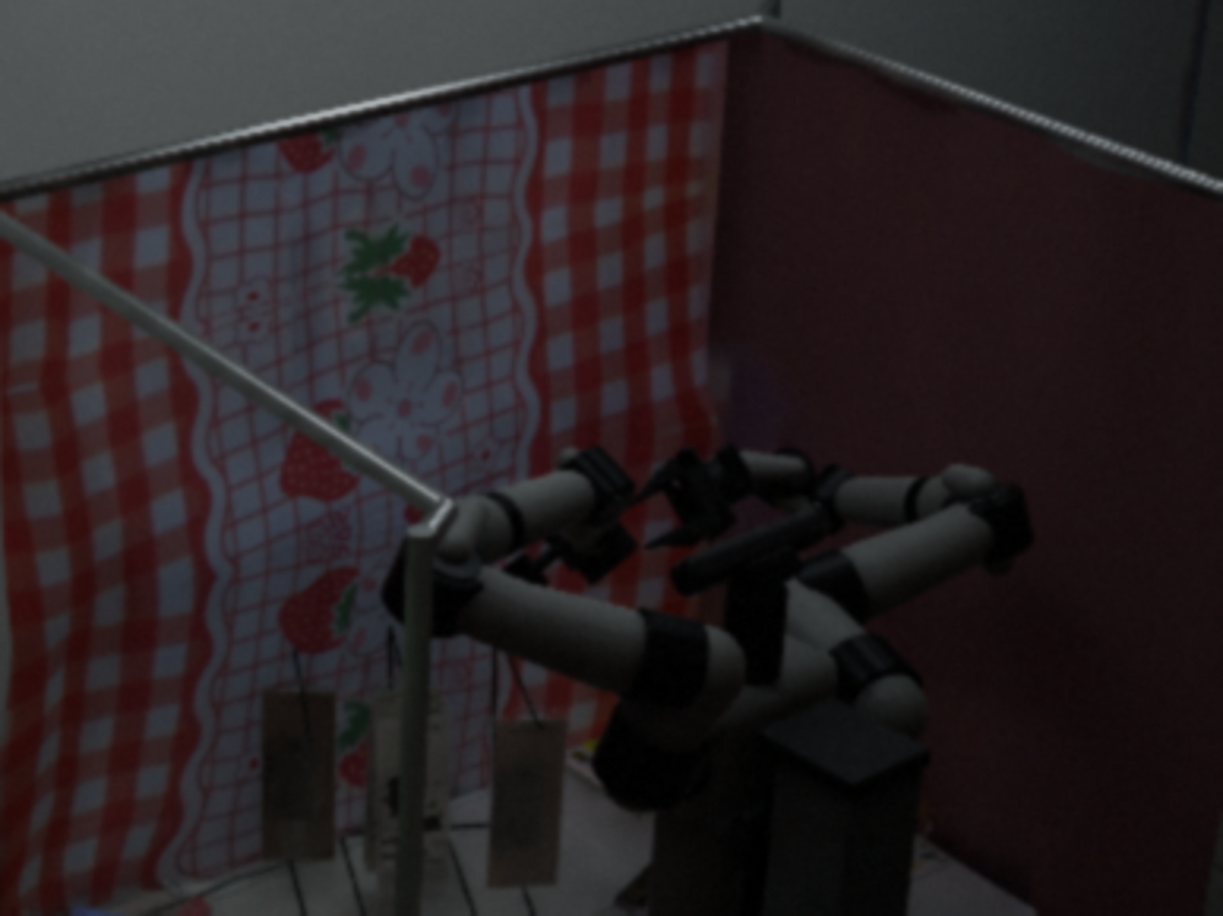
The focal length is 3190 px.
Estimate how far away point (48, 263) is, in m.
2.962
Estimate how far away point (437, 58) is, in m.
4.771
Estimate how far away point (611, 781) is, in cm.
297.1
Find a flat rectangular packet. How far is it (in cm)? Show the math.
Position in the image: (311, 797)
Opposite edges: (259, 770), (337, 770)
Size in pixels = 337 - 259 = 78 px
Real size ≈ 8.7 cm
Depth = focal length · real size / size in pixels = 3190 · 8.7 / 78 = 355.8 cm
